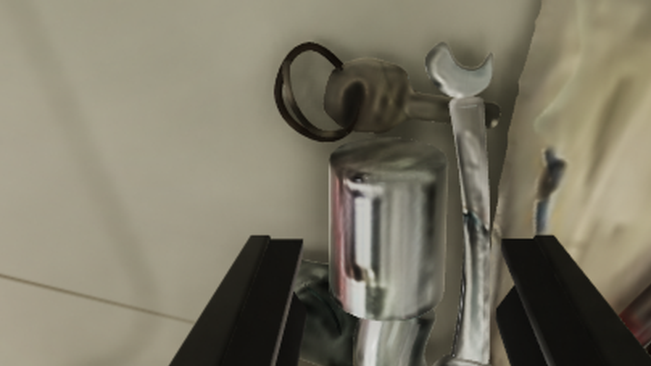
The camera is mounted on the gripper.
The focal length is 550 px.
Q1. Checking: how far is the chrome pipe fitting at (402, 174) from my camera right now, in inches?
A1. I'd say 5.2 inches.

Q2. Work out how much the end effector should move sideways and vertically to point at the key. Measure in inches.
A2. 0.4 inches to the left and 1.4 inches up.

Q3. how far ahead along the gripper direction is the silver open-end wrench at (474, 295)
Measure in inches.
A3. Estimated 1.2 inches.

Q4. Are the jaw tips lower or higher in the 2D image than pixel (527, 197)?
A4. In the 2D image, the jaw tips appear lower than pixel (527, 197).

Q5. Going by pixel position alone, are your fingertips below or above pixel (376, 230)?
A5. The fingertips appear below pixel (376, 230) in the frame.

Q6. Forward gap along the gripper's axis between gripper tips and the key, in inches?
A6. 1.4 inches along the approach axis.

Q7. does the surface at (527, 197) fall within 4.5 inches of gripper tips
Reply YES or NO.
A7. YES

